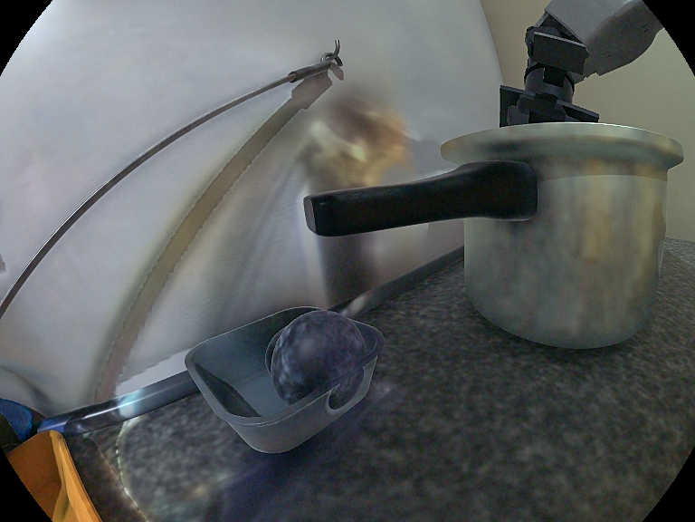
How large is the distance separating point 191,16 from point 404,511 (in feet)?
1.13

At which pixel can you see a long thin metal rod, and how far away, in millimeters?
(315, 68), 198 millimeters

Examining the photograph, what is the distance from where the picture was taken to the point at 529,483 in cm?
7.5

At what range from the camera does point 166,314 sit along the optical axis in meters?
0.16

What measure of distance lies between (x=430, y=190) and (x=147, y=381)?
0.23 m

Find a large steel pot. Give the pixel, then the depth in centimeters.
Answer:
(556, 217), 13.5 centimeters

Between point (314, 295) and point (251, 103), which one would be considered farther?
point (314, 295)

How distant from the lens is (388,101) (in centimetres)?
28.6

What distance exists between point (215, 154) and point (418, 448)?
0.23m

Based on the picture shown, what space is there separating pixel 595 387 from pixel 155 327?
309mm

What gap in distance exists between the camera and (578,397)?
0.365ft

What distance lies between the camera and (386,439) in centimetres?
12.5

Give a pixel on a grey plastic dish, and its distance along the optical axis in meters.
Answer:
[245,378], 0.182 meters

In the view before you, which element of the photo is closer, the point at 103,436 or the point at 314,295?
the point at 103,436

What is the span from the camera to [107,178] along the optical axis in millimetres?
123

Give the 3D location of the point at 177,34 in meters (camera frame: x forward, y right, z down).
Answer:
(0.128, -0.132, -0.175)

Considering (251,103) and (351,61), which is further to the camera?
(351,61)

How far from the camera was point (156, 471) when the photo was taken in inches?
3.71

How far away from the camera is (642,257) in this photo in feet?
0.35

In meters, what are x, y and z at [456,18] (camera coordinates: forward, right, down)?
(0.402, 0.246, -0.546)
